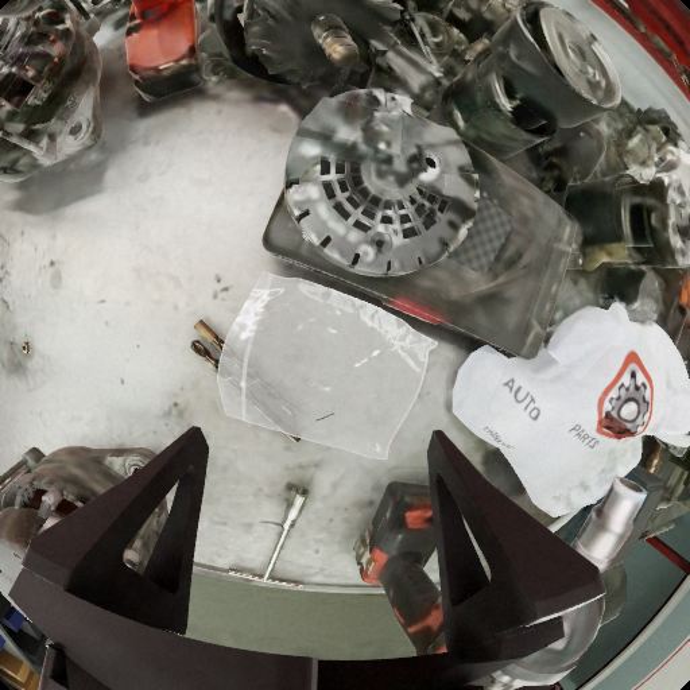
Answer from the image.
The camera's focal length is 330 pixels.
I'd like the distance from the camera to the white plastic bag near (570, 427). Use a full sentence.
Judging by eye, the white plastic bag near (570, 427) is 21 cm from the camera.
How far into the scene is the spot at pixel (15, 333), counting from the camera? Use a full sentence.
The distance from the camera to the spot at pixel (15, 333) comes out to 20 cm.
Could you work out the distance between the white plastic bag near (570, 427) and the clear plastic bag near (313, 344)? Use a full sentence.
The white plastic bag near (570, 427) and the clear plastic bag near (313, 344) are 21 cm apart.
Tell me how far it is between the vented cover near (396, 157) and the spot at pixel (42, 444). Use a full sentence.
The estimated distance from the spot at pixel (42, 444) to the vented cover near (396, 157) is 39 cm.
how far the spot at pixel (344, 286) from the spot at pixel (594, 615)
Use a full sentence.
A straight line from the spot at pixel (344, 286) to the spot at pixel (594, 615) would be 25 cm long.
